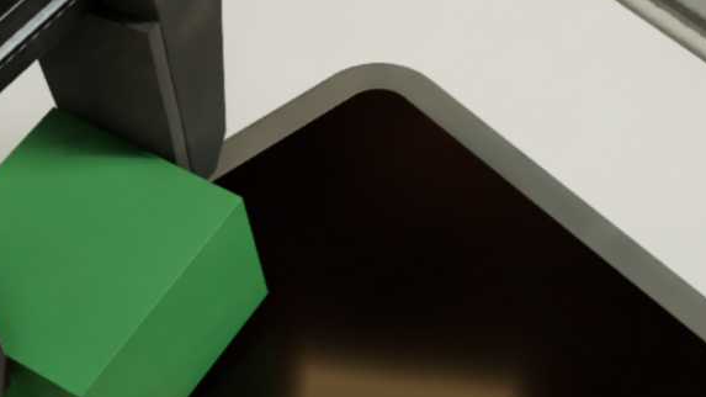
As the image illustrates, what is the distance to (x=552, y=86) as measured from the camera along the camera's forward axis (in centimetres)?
28.1

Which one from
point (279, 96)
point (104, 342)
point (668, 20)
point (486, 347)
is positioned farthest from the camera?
point (668, 20)

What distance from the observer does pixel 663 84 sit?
0.279 metres

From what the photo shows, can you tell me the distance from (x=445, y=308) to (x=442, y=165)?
3.1cm

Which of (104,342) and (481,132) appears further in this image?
(481,132)

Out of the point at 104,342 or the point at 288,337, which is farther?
the point at 288,337

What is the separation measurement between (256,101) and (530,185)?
0.183 ft

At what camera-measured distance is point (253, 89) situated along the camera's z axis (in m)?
0.285

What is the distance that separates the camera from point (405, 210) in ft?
0.845

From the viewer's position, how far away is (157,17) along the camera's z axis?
0.209 m

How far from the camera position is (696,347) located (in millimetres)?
236

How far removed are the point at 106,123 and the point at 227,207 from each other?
1.00 inches

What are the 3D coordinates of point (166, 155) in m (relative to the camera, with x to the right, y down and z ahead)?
(-0.028, -0.006, 0.227)

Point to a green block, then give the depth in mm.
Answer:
(96, 243), 219 mm

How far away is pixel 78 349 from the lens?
209 mm

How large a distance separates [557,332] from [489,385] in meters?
0.015

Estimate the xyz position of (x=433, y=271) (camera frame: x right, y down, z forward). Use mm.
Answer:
(13, 12, 248)

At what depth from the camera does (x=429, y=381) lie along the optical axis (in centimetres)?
23.4
